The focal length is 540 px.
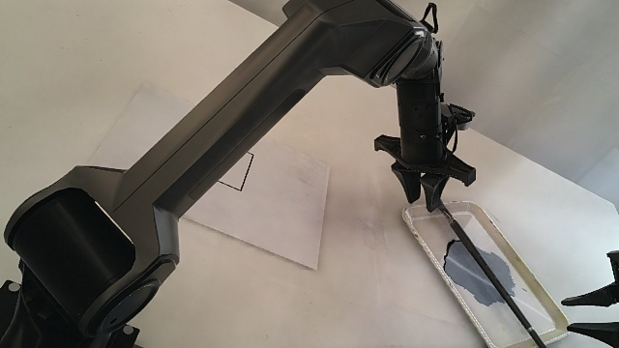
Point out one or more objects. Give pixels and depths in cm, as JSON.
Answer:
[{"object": "dark paint brush", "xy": [497, 283], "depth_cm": 78.7}]

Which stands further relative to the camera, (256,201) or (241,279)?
(256,201)

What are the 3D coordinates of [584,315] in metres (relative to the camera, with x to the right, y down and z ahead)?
(0.437, 0.225, 0.864)

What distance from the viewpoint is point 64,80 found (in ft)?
2.34

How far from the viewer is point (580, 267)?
962mm

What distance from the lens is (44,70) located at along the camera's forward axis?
2.332 feet

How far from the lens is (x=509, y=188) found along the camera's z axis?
3.434ft

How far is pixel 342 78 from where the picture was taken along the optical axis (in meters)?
1.06

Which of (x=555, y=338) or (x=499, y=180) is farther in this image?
(x=499, y=180)

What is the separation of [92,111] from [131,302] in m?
0.41

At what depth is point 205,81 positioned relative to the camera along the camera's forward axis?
852 mm

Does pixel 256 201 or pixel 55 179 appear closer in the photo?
pixel 55 179

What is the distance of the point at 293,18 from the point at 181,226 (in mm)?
329

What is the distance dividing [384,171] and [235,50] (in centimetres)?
33.6

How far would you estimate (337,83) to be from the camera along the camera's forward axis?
1036mm

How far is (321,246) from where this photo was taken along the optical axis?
71.1 cm

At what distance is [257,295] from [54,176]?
0.26 metres

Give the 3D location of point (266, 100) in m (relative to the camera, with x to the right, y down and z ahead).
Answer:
(-0.030, -0.051, 0.376)
